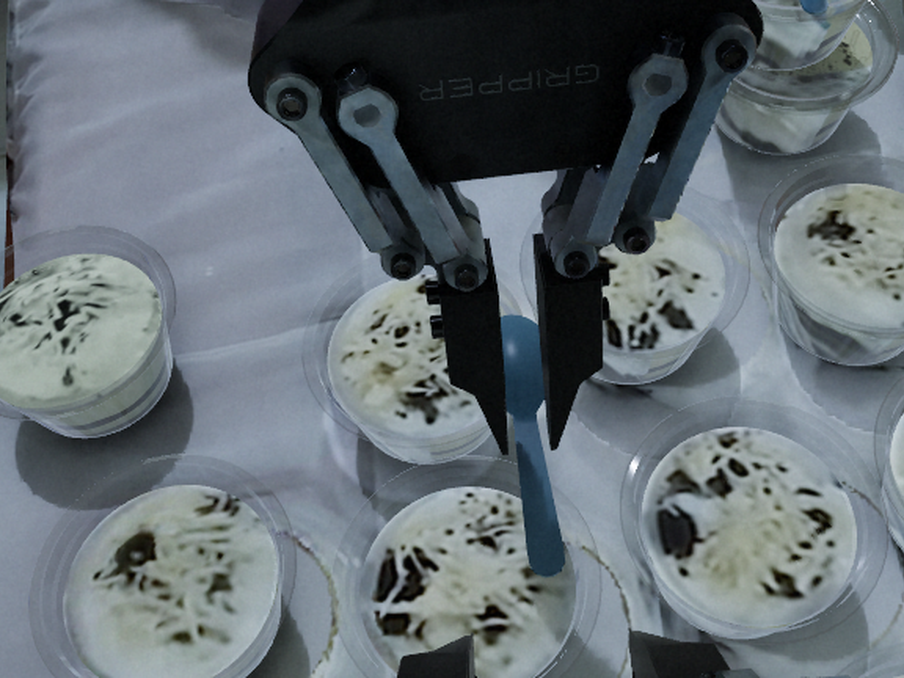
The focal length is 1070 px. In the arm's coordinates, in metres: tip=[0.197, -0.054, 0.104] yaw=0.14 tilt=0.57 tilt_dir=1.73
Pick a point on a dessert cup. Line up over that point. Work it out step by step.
Dessert cup: pixel (110, 316)
Going straight down, the gripper lands: below the image
Offset right in the image ≈ -0.141 m
Offset up in the image ≈ 0.143 m
Image right, in the arm's axes = (cos(yaw), sin(yaw)) = (cos(0.14), sin(0.14)) = (0.990, 0.140)
Image up, in the arm's axes = (-sin(yaw), cos(yaw)) = (-0.140, 0.990)
Move = offset right · image right + offset up · image up = -0.141 · (0.990, 0.140) + 0.143 · (-0.140, 0.990) = (-0.160, 0.122) m
Target = tip + move = (0.197, -0.054) + (-0.160, 0.122) = (0.037, 0.068) m
Distance to move = √((-0.160)² + 0.122²) = 0.201 m
Already lined up (within 0.02 m)? 0.201 ≥ 0.02, so no
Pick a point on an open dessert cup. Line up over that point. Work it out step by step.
Open dessert cup: pixel (832, 275)
Going straight down, the gripper lands: below the image
Offset right in the image ≈ 0.109 m
Offset up in the image ≈ 0.144 m
Image right, in the arm's axes = (cos(yaw), sin(yaw)) = (cos(0.14), sin(0.14)) = (0.990, 0.140)
Image up, in the arm's axes = (-sin(yaw), cos(yaw)) = (-0.140, 0.990)
Move = offset right · image right + offset up · image up = 0.109 · (0.990, 0.140) + 0.144 · (-0.140, 0.990) = (0.088, 0.158) m
Target = tip + move = (0.197, -0.054) + (0.088, 0.158) = (0.285, 0.104) m
Distance to move = √(0.088² + 0.158²) = 0.181 m
Already lined up (within 0.02 m)? 0.181 ≥ 0.02, so no
